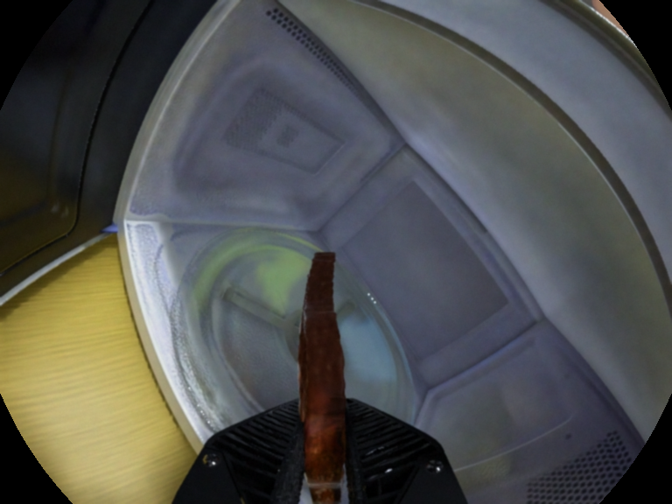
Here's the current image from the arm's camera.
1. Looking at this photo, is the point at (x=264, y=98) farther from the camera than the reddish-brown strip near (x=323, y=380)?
yep
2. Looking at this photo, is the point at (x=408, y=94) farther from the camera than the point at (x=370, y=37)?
yep
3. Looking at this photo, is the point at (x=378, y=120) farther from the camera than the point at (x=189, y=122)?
yep
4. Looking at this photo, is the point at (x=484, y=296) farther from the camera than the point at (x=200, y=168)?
yep
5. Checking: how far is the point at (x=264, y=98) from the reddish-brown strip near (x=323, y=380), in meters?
Around 0.182m, point to point.
